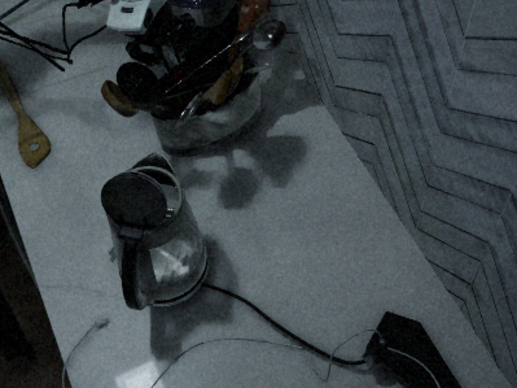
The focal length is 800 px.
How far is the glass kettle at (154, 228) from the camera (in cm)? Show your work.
Physical size ≈ 13.3 cm
Edges: (112, 243), (192, 215)
Apparent size = √((192 - 112)² + (243 - 215)²) = 85 px
Distance = focal length · physical size / apparent size = 800 · 13.3 / 85 = 125.2 cm
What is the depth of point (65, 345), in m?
1.352
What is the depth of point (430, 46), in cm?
109.6
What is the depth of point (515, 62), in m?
0.919
